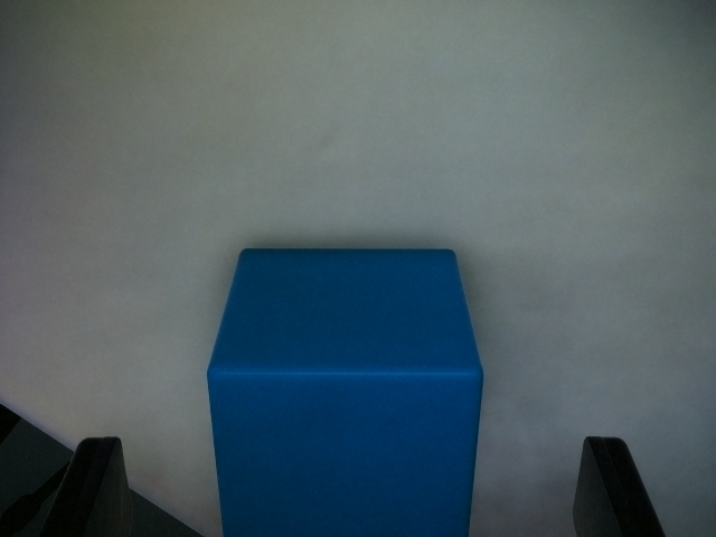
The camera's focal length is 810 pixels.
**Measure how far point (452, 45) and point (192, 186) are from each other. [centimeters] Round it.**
6 centimeters.

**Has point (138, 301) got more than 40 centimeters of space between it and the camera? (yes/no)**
No.

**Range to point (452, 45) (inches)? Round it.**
7 inches.

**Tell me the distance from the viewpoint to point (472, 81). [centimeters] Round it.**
17 centimeters.

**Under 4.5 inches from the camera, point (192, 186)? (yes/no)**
No.

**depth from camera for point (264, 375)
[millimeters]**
144 millimeters.

